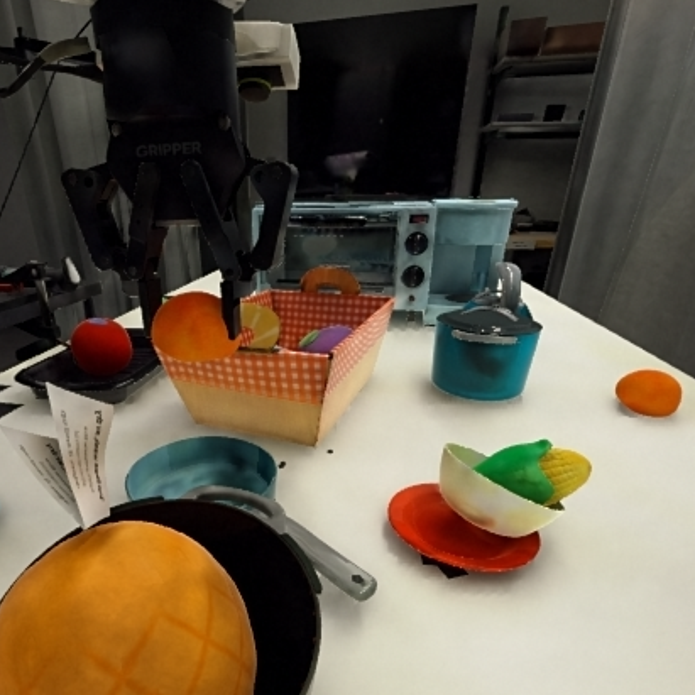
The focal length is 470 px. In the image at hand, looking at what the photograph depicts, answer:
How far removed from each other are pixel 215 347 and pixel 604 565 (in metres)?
0.285

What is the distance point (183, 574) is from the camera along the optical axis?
13.3cm

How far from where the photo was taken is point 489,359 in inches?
21.49

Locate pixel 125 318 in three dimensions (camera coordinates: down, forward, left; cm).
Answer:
(-5.6, 89.6, 45.1)

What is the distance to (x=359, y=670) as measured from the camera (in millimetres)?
220

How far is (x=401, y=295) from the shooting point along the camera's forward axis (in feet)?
2.881

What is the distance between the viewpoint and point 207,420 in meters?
0.461

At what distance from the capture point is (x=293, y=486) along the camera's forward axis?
1.221 ft

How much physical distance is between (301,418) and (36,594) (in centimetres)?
31.0

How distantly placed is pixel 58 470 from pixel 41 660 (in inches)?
2.08

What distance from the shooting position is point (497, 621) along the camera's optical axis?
26.0cm

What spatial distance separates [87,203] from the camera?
0.891 feet

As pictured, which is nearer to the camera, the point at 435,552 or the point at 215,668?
the point at 215,668

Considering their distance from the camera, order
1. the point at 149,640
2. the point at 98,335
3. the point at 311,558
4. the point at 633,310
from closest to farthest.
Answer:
1. the point at 149,640
2. the point at 311,558
3. the point at 98,335
4. the point at 633,310

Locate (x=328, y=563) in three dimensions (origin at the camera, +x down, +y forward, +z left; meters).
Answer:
(0.126, 0.258, 0.013)

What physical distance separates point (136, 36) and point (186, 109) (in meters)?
0.036

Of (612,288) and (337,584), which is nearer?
(337,584)
